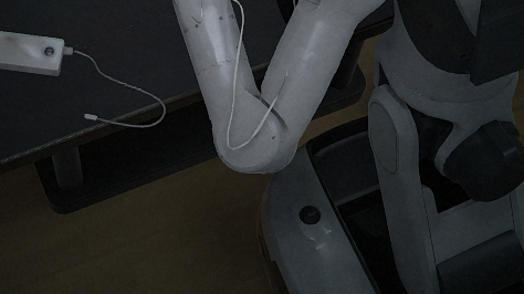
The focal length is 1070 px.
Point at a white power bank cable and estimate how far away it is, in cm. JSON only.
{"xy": [87, 115], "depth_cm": 199.9}
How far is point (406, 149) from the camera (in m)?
1.912
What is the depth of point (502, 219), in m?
2.067
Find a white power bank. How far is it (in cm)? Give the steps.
Pixel: (41, 61)
Edges: (20, 71), (25, 34)
Apparent size = √((25 - 20)² + (71 - 34)²) = 37 px
Real size ≈ 7.3 cm
Distance = focal length · real size / apparent size = 1070 · 7.3 / 37 = 211.1 cm
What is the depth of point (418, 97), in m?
1.816
